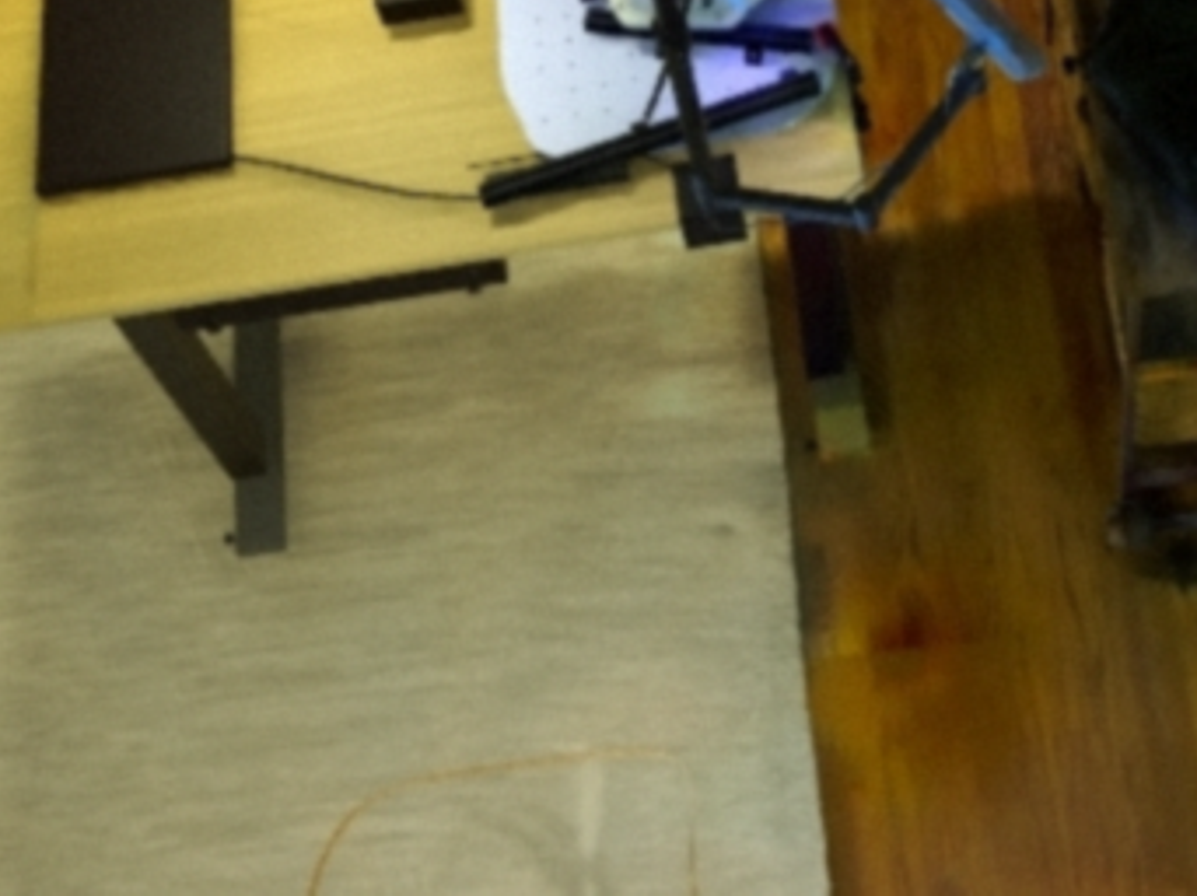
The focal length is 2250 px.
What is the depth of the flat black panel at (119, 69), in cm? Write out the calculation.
True size ≈ 27.4 cm
Opposite edges: (39, 72), (230, 67)
Apparent size = √((230 − 39)² + (72 − 67)²) = 191 px
Depth = focal length × true size / apparent size = 2250 × 27.4 / 191 = 322.8 cm
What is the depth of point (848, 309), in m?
3.666
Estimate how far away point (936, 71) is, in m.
3.952
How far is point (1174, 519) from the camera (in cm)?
343.2
